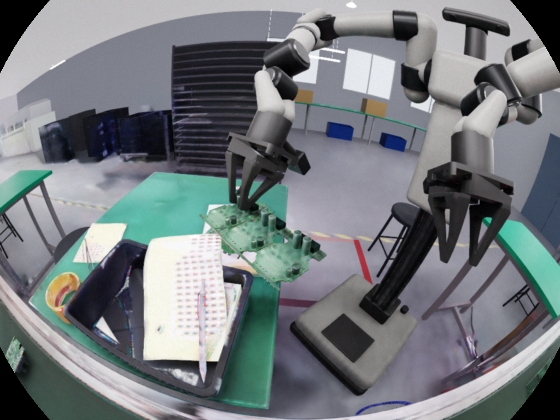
What distance is the circuit board located at (287,258) from the camera at?
A: 10 inches
B: 16 inches
C: 27 inches
A: 10 inches
How much distance separates the camera from the point at (260,204)?
A: 21 inches
B: 42 inches
C: 29 inches
A: 21 inches
What distance is the writing utensil located at (202,342) from the camera at?
A: 8 inches
B: 13 inches
A: 8 inches
